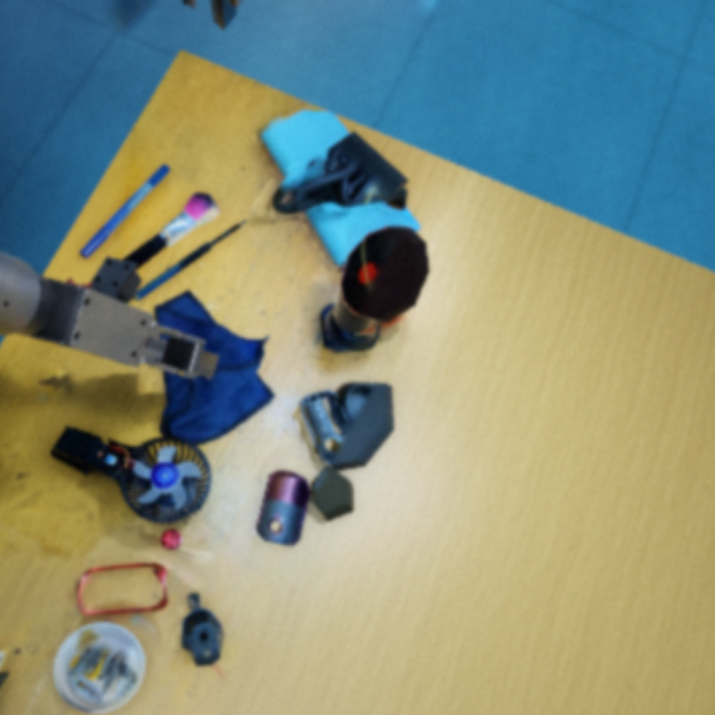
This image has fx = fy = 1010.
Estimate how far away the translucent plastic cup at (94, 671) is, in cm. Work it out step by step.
Real span ≈ 6.9 cm
Opposite edges: (66, 700), (133, 634)
Span in the image = √((133 − 66)² + (700 − 634)²) = 94 px
Depth = focal length × real span ÷ span in the image = 1010 × 6.9 ÷ 94 = 74.1 cm
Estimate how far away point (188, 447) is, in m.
0.87
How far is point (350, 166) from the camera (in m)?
0.98
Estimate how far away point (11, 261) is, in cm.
61.9
